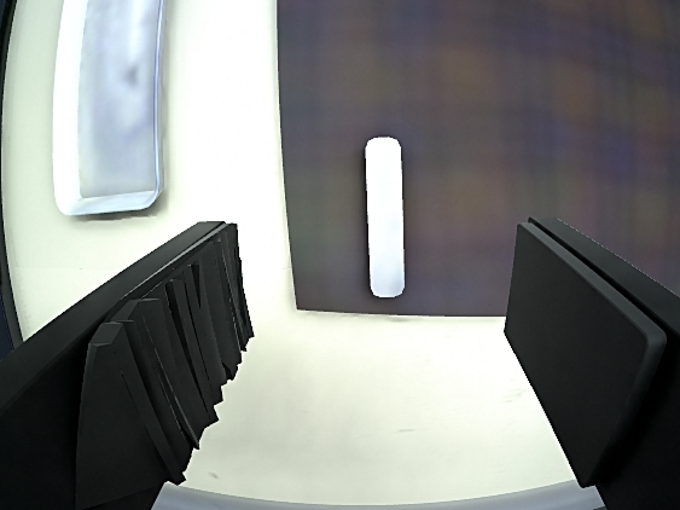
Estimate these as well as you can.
Along the gripper's pointing direction, how far is the fingertip plane from the shallow rectangular tray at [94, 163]?
A: 0.070 m B: 0.111 m
B
Left or right of the gripper: the shallow rectangular tray?
A: right B: left
B
Left/right offset of the surface at [453, 173] with respect to the end effector?
A: right: 0.036 m B: left: 0.036 m
A
